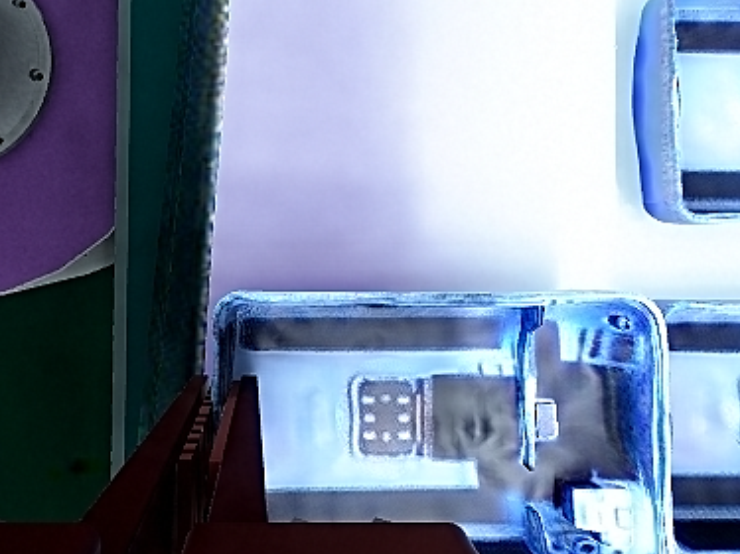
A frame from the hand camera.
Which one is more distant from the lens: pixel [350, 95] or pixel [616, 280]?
Pixel [616, 280]

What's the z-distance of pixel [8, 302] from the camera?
Approximately 0.772 m

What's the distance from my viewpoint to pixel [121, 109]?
Approximately 0.126 m

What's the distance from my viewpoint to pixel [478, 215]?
Approximately 0.145 m

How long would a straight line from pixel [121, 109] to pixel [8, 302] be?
Approximately 0.869 m

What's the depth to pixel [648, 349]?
Approximately 0.127 m

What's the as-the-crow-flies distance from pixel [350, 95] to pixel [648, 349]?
Approximately 0.094 m

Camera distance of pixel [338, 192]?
Approximately 0.136 m

